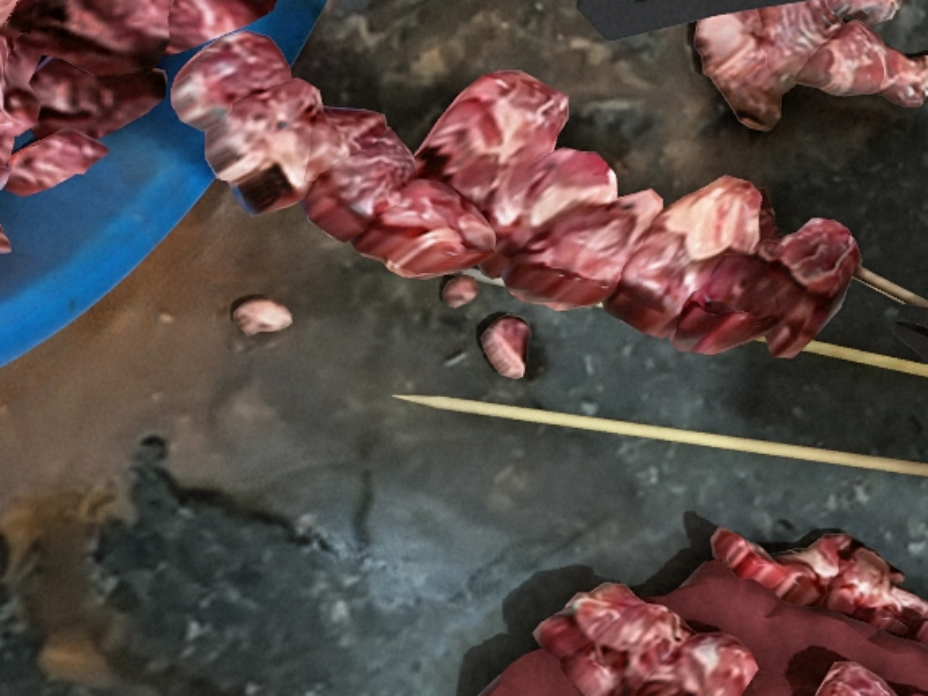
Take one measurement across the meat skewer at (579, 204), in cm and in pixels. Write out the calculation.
True span ≈ 22.3 cm
Edge pixels: (170, 94), (922, 298)
Span in pixels = √((922 - 170)² + (298 - 94)²) = 779 px
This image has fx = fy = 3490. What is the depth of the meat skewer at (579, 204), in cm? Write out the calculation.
Depth = focal length · true span / span in pixels = 3490 · 22.3 / 779 = 99.9 cm
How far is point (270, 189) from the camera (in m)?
1.00
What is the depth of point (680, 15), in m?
0.94
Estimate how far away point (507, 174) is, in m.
1.00
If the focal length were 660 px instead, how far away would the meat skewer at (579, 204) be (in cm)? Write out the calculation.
Depth = focal length · true span / span in pixels = 660 · 22.3 / 779 = 18.9 cm
